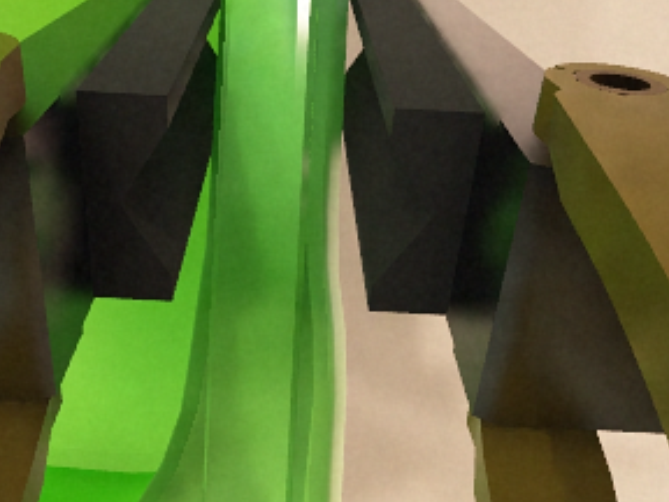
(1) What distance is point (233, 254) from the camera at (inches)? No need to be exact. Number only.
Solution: 4
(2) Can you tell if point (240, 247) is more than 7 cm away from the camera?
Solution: Yes
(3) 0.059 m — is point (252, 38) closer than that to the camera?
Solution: No
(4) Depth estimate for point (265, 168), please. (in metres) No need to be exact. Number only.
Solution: 0.09
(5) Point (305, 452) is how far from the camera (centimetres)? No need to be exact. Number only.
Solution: 9
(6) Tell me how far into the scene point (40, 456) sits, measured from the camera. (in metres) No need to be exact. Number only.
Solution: 0.06
